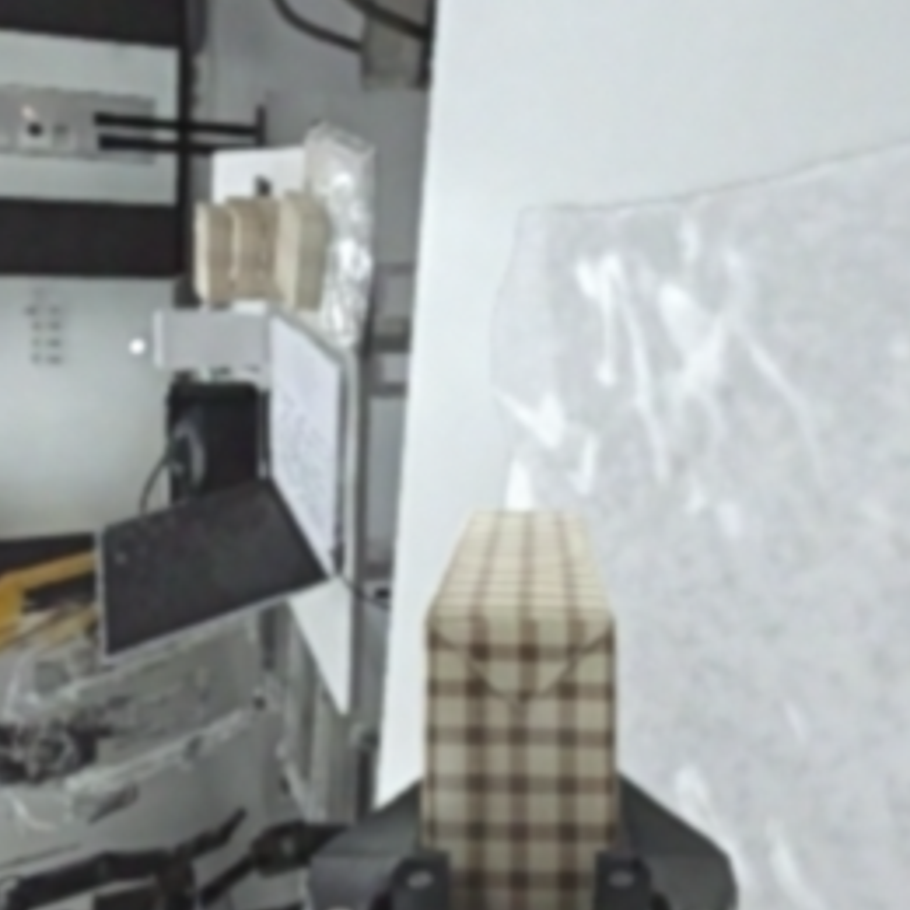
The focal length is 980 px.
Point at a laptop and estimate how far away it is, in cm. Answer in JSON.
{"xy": [271, 526], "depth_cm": 117.4}
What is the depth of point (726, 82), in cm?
22.5
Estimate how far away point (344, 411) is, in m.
1.003
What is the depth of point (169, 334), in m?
1.364
